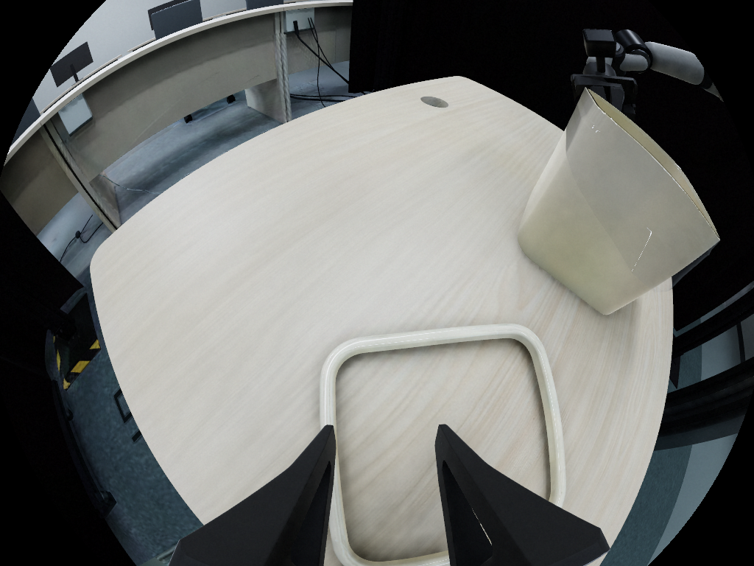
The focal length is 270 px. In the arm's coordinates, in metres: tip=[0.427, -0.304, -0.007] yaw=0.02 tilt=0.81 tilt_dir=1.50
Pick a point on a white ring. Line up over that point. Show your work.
White ring: pixel (447, 337)
Going straight down, the gripper lands at: (374, 430)
Gap right in the picture ≈ 0.045 m
Gap up in the picture ≈ 0.057 m
Picture right, in the arm's axes = (cos(yaw), sin(yaw)) = (cos(0.02), sin(0.02)) = (1.000, 0.020)
Picture up, in the arm's axes = (-sin(yaw), cos(yaw)) = (-0.020, 1.000)
Move = gap right × picture right + gap up × picture up = 0.045 × (1.000, 0.020) + 0.057 × (-0.020, 1.000) = (0.044, 0.058) m
New position = tip + move = (0.427, -0.304) + (0.044, 0.058) = (0.471, -0.246) m
Length of the move = √(0.044² + 0.058²) = 0.073 m
Lined up already (within 0.02 m)? 0.073 ≥ 0.02, so no
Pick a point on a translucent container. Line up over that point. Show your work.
Translucent container: pixel (618, 158)
Going straight down, the gripper lands at: (374, 430)
Gap right in the picture ≈ 0.145 m
Gap up in the picture ≈ 0.129 m
Picture right, in the arm's axes = (cos(yaw), sin(yaw)) = (cos(0.02), sin(0.02)) = (1.000, 0.020)
Picture up, in the arm's axes = (-sin(yaw), cos(yaw)) = (-0.020, 1.000)
Move = gap right × picture right + gap up × picture up = 0.145 × (1.000, 0.020) + 0.129 × (-0.020, 1.000) = (0.142, 0.132) m
New position = tip + move = (0.427, -0.304) + (0.142, 0.132) = (0.569, -0.172) m
Length of the move = √(0.142² + 0.132²) = 0.194 m
Lined up already (within 0.02 m)? 0.194 ≥ 0.02, so no
